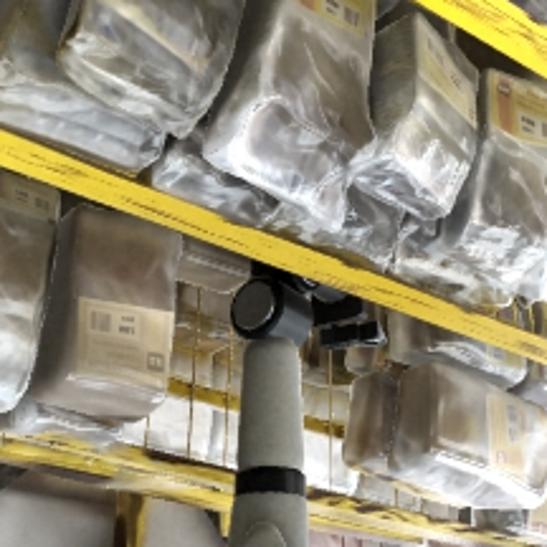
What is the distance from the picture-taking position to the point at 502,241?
2.701 feet

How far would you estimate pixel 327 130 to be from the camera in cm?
71.6

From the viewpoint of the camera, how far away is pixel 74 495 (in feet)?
6.144

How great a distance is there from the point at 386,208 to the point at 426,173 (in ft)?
0.243

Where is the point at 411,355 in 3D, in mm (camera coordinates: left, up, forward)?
(-162, -94, 1130)

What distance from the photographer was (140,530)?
6.146 ft

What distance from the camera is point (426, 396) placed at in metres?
1.090

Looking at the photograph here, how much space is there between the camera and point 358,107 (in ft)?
2.387

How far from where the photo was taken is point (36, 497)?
1827 mm

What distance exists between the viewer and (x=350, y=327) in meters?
1.046

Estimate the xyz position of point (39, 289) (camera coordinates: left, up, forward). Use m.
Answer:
(0.200, -0.013, 0.812)

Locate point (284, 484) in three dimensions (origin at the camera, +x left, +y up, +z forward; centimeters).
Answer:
(-1.0, -17.9, 83.8)

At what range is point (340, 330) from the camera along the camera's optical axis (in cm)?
105.3
